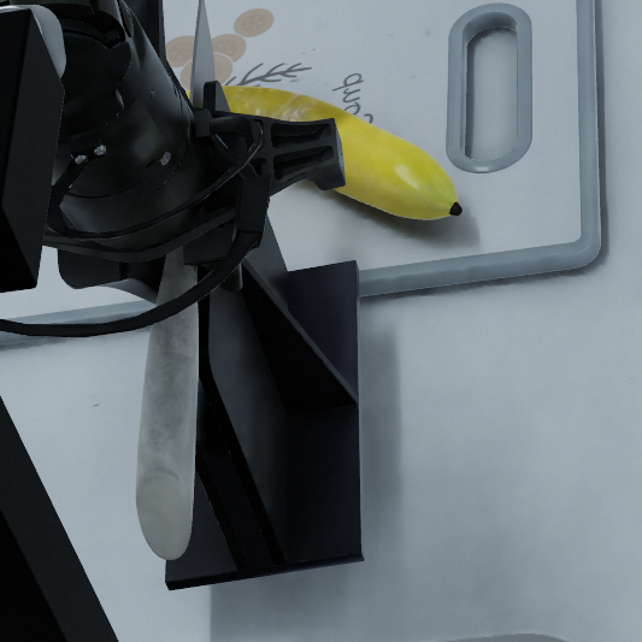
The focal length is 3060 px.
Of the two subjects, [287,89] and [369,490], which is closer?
[369,490]

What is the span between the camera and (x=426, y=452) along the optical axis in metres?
1.264

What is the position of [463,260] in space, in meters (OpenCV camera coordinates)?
(0.061, -0.026, 1.315)

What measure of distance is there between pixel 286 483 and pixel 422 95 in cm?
25.2

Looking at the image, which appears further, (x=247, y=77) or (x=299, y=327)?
(x=247, y=77)

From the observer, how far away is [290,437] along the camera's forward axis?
1231 millimetres

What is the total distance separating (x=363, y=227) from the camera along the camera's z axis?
1.344 m

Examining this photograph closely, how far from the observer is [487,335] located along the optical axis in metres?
1.299

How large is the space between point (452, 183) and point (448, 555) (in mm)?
177

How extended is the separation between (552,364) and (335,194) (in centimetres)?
14.3

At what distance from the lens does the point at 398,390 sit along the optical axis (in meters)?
1.290

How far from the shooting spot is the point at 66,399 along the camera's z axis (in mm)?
1332

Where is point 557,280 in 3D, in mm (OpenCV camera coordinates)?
(101, -18, 1311)

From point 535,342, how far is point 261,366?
0.143m

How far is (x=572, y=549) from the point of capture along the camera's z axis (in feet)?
3.977

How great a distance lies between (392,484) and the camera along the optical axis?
4.122ft

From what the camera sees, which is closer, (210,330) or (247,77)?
(210,330)
